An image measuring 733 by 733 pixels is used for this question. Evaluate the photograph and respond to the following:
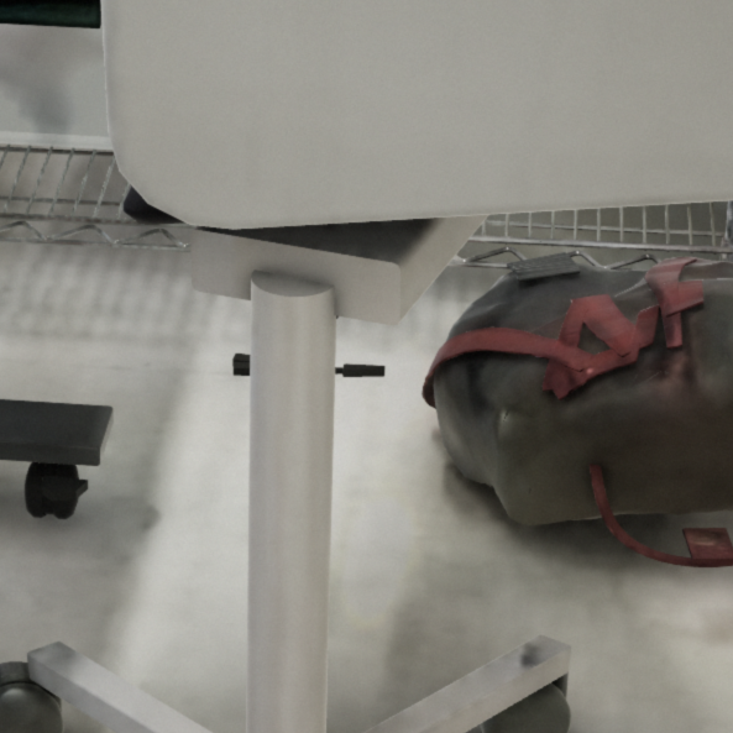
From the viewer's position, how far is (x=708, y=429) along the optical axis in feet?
7.899

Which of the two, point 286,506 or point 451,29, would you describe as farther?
point 286,506

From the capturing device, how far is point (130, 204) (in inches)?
70.35

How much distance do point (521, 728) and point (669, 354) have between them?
34.6 cm

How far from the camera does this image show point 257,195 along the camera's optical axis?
1733 mm

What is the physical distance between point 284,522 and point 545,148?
30.5 centimetres

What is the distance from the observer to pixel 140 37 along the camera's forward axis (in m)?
1.676

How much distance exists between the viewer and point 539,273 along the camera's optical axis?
2636 millimetres

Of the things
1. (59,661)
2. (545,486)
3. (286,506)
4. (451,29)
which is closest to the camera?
(451,29)

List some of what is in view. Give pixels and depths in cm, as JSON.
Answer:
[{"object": "rucksack", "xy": [614, 386], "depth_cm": 242.9}]

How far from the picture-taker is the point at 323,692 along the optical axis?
6.362 feet

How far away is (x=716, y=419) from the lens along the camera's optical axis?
2.401m

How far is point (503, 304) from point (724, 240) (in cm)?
23.4

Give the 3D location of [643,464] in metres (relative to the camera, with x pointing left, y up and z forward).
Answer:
(-0.215, -0.076, 2.443)

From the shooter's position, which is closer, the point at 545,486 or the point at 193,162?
the point at 193,162

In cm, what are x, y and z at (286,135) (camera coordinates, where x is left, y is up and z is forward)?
(4.4, 12.5, 170.6)

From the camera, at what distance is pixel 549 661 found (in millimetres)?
2221

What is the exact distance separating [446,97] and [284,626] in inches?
15.04
